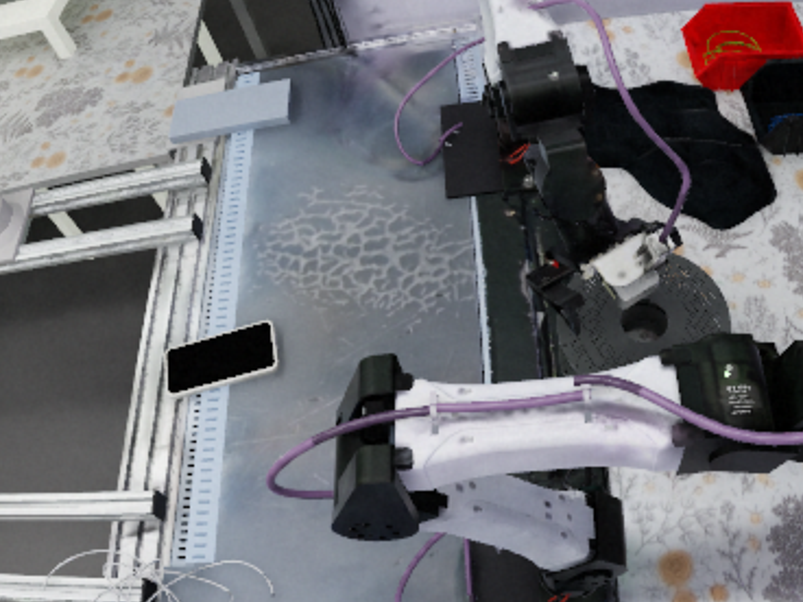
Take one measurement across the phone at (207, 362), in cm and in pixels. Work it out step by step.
Actual span ≈ 15.6 cm
Endpoints: (166, 374), (276, 344)
Span in pixels = √((276 - 166)² + (374 - 344)²) = 114 px
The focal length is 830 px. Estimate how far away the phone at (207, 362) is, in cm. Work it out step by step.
Depth = focal length · actual span / span in pixels = 830 · 15.6 / 114 = 113.6 cm
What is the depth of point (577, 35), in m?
1.216
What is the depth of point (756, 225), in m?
0.955
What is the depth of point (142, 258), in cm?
231.2
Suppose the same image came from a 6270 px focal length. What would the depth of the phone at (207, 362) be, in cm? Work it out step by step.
Depth = focal length · actual span / span in pixels = 6270 · 15.6 / 114 = 858.0 cm
